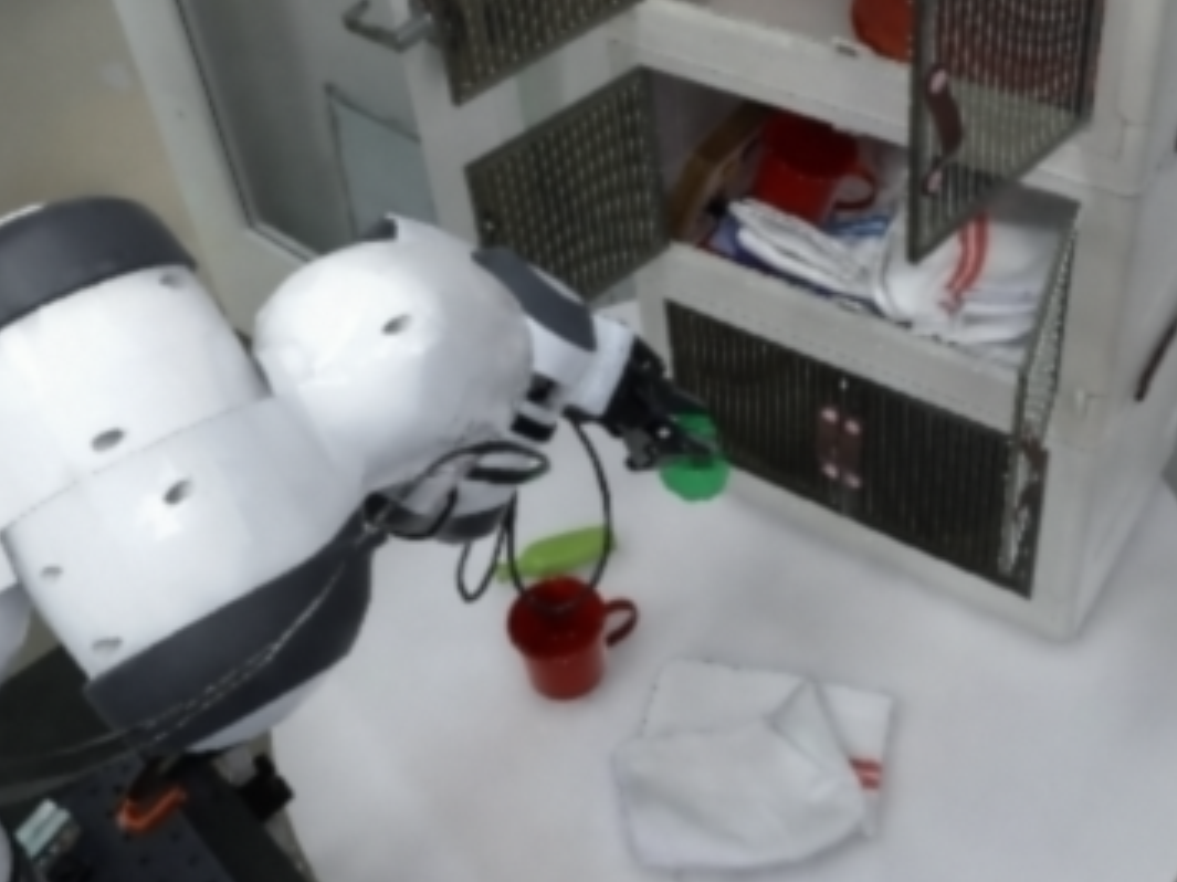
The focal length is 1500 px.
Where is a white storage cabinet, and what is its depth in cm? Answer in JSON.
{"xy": [943, 489], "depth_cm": 137.9}
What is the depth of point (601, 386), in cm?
101.6
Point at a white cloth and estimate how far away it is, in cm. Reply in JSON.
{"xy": [717, 734], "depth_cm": 134.7}
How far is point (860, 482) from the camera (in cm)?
142.8
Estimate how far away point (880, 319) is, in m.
1.30
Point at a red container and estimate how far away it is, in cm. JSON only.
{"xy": [558, 648], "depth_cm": 144.5}
